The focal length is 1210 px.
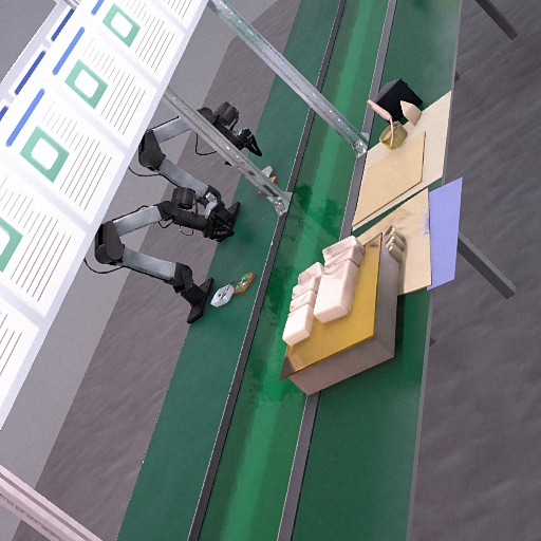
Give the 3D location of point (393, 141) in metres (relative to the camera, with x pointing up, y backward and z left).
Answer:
(0.395, -3.698, -0.376)

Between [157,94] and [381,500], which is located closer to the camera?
[381,500]

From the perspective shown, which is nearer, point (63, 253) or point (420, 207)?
point (63, 253)

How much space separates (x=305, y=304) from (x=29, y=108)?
85.1 centimetres

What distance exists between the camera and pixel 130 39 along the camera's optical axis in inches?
127.26

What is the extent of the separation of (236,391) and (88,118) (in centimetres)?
90.5

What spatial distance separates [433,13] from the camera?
4.338 meters

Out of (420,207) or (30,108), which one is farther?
(420,207)

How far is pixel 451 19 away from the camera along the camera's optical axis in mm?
4145

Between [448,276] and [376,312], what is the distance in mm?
193

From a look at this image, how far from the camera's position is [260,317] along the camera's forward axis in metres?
3.614

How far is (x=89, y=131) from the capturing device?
9.466 feet

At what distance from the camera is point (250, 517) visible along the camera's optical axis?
2.824 m

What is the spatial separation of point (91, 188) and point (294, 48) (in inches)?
112.73

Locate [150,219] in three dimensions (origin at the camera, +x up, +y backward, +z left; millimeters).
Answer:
(168, -3978, 394)

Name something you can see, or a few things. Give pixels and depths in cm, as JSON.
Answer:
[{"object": "metal frame pillar", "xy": [174, 101], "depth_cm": 391.9}, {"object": "beige board", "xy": [437, 134], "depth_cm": 353.9}, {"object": "cardboard", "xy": [413, 210], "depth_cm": 329.6}]

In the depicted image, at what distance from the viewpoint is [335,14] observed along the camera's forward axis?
5.328 metres

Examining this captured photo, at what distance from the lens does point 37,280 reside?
249.0cm
